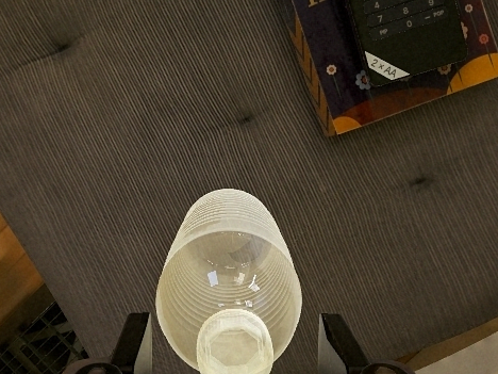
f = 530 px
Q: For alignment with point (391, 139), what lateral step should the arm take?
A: 111 mm right
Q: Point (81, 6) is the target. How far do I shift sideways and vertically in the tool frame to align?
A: 98 mm left; 139 mm up
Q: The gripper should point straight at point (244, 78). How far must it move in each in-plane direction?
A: 14 mm right; 91 mm up
